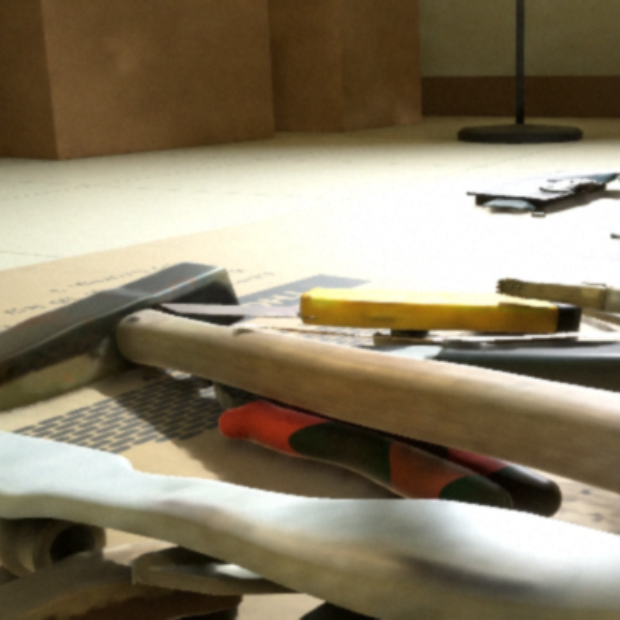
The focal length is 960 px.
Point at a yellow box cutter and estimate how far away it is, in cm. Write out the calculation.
Position in the image: (414, 304)
Opposite edges: (160, 306), (581, 315)
Apparent size = √((581 - 160)² + (315 - 306)²) = 421 px
Real size ≈ 21.2 cm
Depth = focal length · real size / apparent size = 960 · 21.2 / 421 = 48.3 cm
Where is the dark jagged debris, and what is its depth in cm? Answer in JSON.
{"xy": [537, 191], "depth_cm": 98.1}
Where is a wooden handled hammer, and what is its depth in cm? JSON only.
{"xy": [406, 396], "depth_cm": 29.8}
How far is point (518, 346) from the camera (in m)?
0.42
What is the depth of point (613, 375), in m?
0.39
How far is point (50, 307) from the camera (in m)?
0.58
